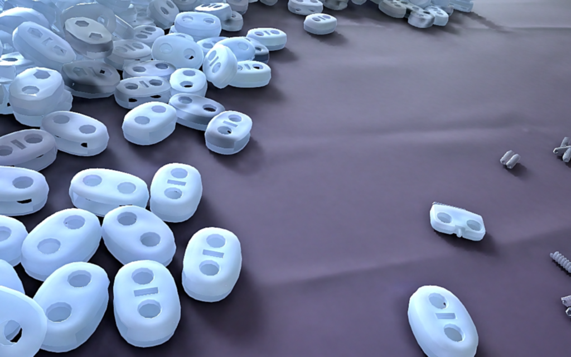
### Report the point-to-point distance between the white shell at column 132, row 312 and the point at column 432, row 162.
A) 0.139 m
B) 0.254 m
A

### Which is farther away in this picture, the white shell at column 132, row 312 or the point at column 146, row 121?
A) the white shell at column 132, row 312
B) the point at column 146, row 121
B

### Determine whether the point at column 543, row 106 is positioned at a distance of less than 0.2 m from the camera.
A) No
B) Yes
A

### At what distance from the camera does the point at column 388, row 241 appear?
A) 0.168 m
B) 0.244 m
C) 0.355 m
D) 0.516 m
A

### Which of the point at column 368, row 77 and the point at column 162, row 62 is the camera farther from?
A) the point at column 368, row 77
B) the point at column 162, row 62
A

